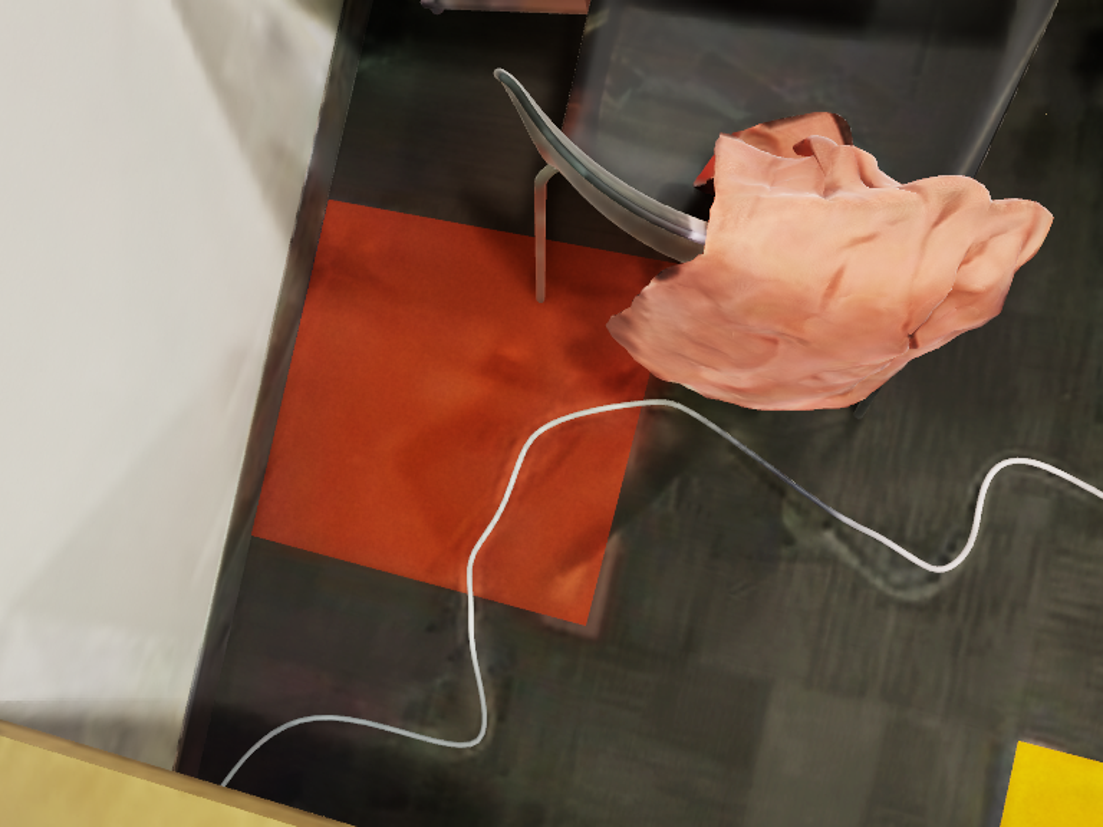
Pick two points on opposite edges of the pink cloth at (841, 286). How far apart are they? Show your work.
Real size ~ 21.9 cm
Endpoints: (710, 208), (940, 345)
Size in the image = sqrt((940 - 710)**2 + (345 - 208)**2) = 268 px
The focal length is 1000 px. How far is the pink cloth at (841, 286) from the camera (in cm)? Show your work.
Distance = focal length * real size / size in the image = 1000 * 21.9 / 268 = 81.7 cm
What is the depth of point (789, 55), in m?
1.11
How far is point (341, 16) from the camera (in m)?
1.60
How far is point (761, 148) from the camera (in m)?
1.10
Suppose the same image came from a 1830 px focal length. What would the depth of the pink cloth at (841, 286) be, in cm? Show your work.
Distance = focal length * real size / size in the image = 1830 * 21.9 / 268 = 149.5 cm
